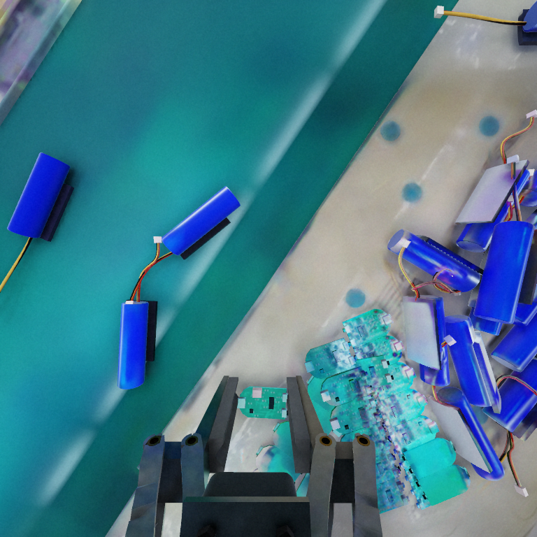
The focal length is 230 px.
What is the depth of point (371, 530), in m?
0.075
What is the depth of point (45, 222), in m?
0.195
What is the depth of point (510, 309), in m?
0.145
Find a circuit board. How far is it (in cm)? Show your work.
Location: (379, 375)
Edge pixels: (371, 356), (377, 385)
Size in pixels = sqrt((377 - 371)**2 + (385 - 356)**2) = 30 px
Physical size ~ 2.5 cm
Depth = focal length * physical size / size in pixels = 230 * 2.5 / 30 = 19.2 cm
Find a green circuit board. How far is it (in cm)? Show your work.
Location: (274, 403)
Edge pixels: (238, 401), (285, 403)
Size in pixels = sqrt((285 - 238)**2 + (403 - 401)**2) = 47 px
Physical size ~ 3.8 cm
Depth = focal length * physical size / size in pixels = 230 * 3.8 / 47 = 18.6 cm
